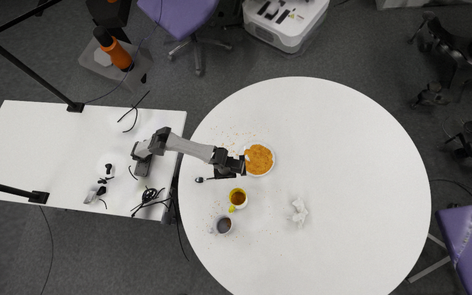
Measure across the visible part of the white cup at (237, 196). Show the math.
Real span ≈ 10.2 cm
Edges: (237, 208), (238, 187)
Span in pixels = √((238 − 237)² + (208 − 187)²) = 21 px
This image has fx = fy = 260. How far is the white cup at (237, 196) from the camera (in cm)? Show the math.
Depth = focal length × real span ÷ span in pixels = 260 × 10.2 ÷ 21 = 126.3 cm
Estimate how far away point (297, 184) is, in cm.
128.8
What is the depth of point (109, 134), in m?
1.48
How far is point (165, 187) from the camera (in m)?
1.33
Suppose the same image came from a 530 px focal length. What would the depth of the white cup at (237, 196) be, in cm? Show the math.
Depth = focal length × real span ÷ span in pixels = 530 × 10.2 ÷ 21 = 257.4 cm
